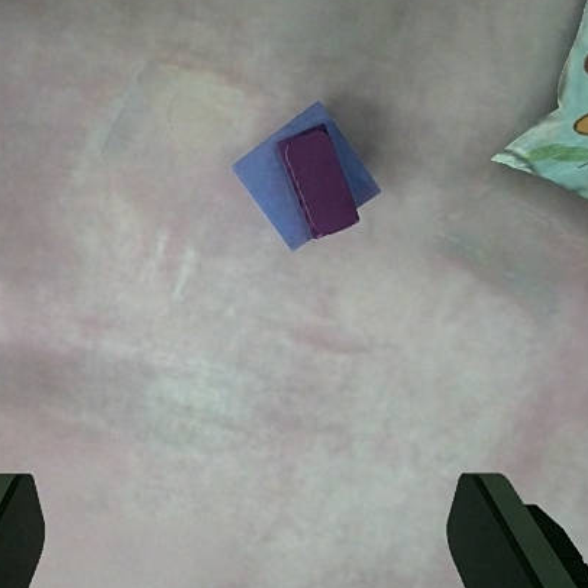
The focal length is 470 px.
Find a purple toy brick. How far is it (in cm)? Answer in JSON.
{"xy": [307, 157], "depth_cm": 26.2}
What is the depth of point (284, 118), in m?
0.36
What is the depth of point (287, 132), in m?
0.29
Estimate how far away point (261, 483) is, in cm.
43.0
